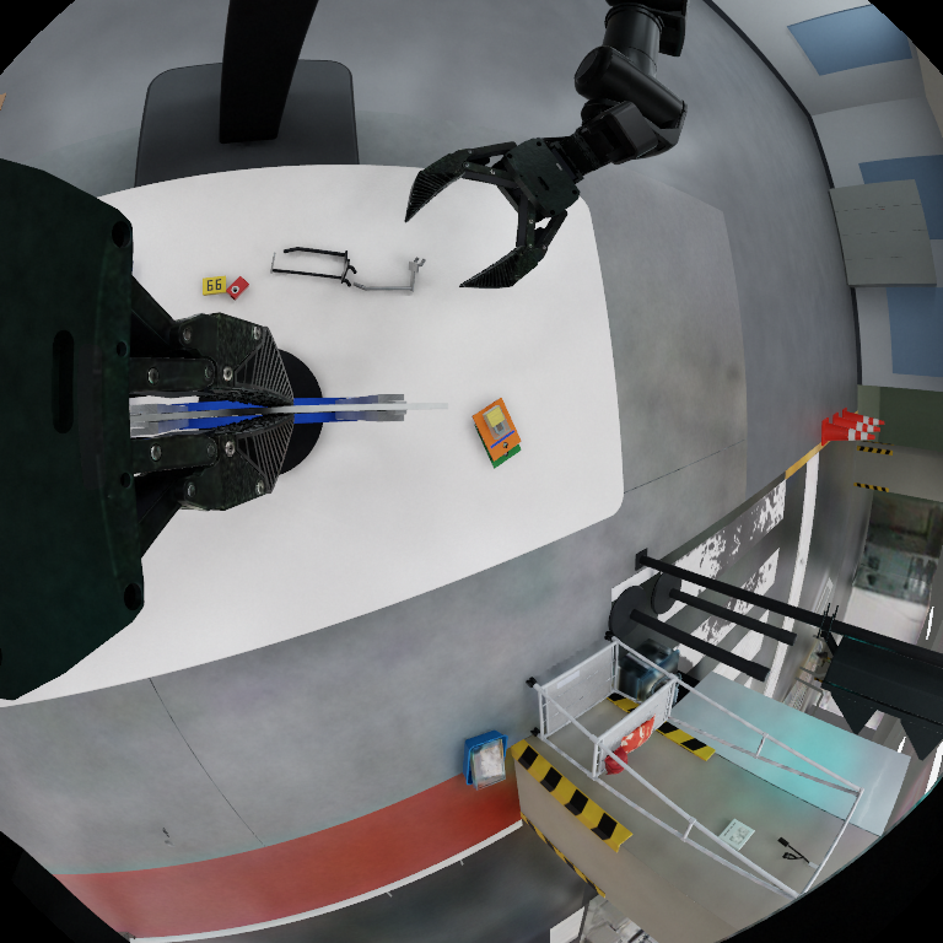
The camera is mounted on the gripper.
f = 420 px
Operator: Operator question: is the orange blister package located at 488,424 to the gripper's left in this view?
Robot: No
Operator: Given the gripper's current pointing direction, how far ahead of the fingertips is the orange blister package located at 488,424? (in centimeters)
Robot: 38.6
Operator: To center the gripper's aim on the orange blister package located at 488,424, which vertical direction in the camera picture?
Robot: down
